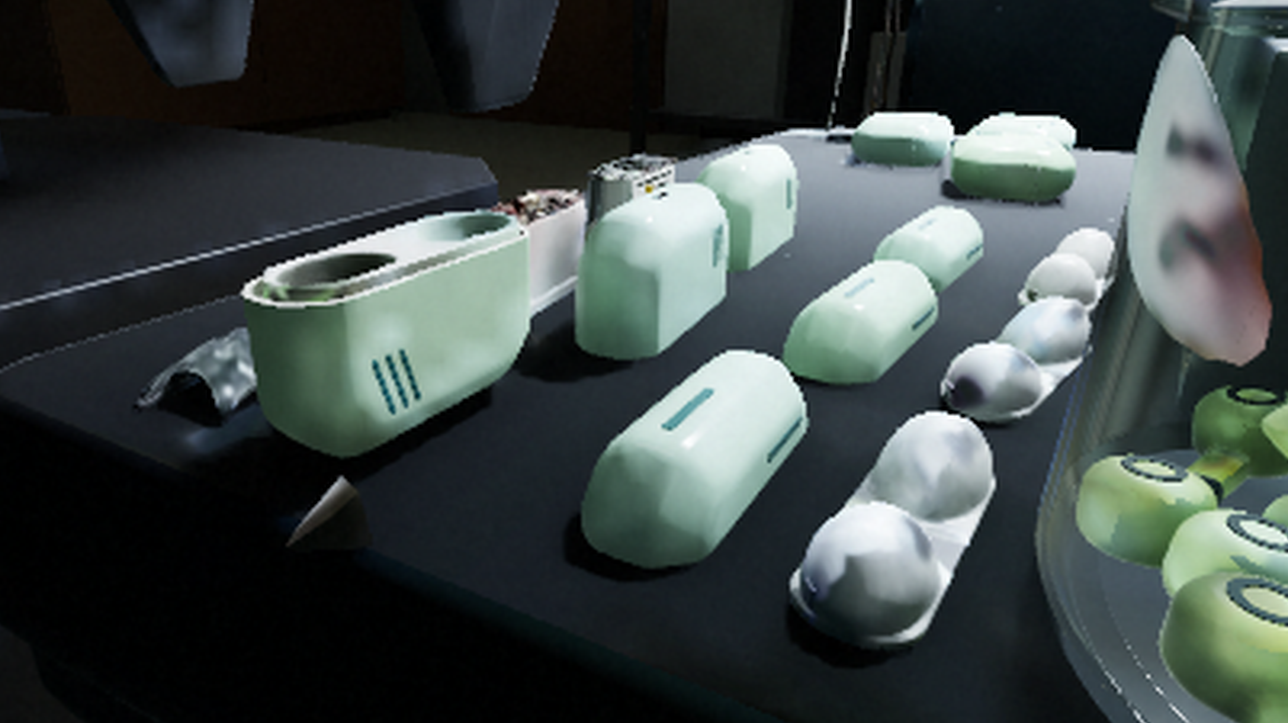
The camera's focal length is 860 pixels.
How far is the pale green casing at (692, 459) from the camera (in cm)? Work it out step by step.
Actual size ≈ 2.1 cm
Edges: (640, 417), (748, 504)
Apparent size = √((748 − 640)² + (504 − 417)²) = 139 px
Depth = focal length × actual size / apparent size = 860 × 2.1 / 139 = 13.0 cm
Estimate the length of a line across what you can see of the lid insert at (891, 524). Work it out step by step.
Actual size ≈ 1.7 cm
Edges: (848, 503), (960, 559)
Apparent size = √((960 − 848)² + (559 − 503)²) = 125 px
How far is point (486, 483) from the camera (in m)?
0.138
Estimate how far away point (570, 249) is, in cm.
22.9
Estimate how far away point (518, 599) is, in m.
0.111
